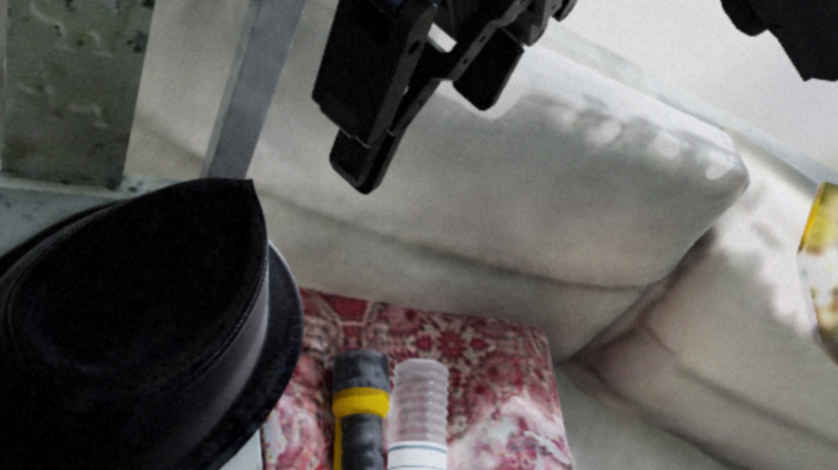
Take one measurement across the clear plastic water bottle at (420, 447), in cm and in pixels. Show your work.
Physical span: about 6.1 cm
Opposite edges: (389, 446), (447, 449)
Span in the image = sqrt((447 - 389)^2 + (449 - 446)^2) = 58 px
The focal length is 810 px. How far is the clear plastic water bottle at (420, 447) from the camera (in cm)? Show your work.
Depth = focal length * physical span / span in the image = 810 * 6.1 / 58 = 85.2 cm
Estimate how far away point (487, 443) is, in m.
0.89
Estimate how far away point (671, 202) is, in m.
0.97
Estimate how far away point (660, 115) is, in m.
0.95
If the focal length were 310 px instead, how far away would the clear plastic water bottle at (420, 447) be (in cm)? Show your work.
Depth = focal length * physical span / span in the image = 310 * 6.1 / 58 = 32.6 cm
